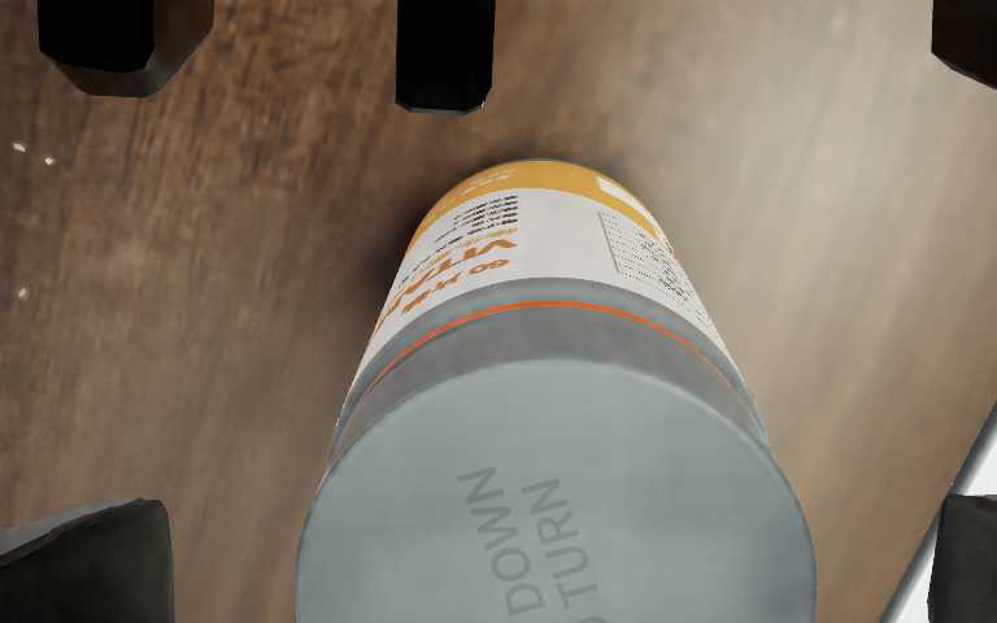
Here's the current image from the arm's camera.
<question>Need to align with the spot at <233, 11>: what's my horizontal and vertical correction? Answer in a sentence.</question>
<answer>I'd say 5.3cm to the left and 4.3cm up.</answer>
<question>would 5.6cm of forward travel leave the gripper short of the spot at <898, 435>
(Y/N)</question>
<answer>Y.</answer>
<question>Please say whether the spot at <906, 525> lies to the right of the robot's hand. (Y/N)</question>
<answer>Y.</answer>
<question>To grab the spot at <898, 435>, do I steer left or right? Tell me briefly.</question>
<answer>Should be right.</answer>
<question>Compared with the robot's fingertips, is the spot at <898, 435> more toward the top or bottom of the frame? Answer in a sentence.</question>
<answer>The spot at <898, 435> is nearer the top of the frame than the robot's fingertips.</answer>
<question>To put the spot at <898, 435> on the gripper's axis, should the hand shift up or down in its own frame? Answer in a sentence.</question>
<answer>It's down.</answer>
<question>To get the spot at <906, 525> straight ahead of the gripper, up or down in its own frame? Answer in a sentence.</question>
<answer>It's down in the gripper's frame.</answer>
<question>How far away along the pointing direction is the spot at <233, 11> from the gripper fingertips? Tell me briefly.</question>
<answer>Approximately 10.9cm.</answer>
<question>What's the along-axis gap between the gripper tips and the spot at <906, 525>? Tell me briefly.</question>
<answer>Approx. 10.1cm.</answer>
